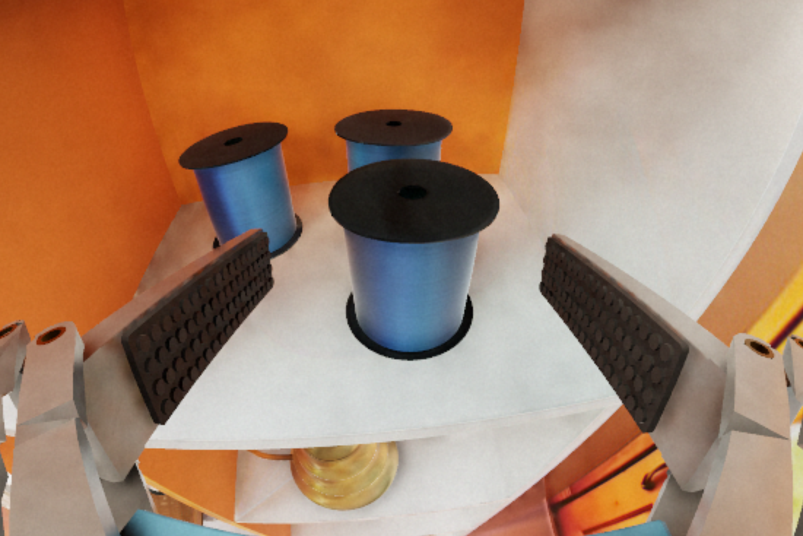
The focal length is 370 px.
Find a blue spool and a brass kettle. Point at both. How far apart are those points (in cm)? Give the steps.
Blue spool: at (421, 234), depth ~ 16.2 cm
Brass kettle: at (329, 481), depth ~ 39.4 cm
Offset across the image ~ 24.4 cm
Depth offset = 39.4 - 16.2 = 23.2 cm
Straight-line distance = sqrt(offset across the image**2 + depth offset**2) = sqrt(24.4**2 + 23.2**2) = 33.7 cm
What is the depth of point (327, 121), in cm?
32.8
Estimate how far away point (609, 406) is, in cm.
23.3
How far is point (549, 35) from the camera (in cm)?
22.4
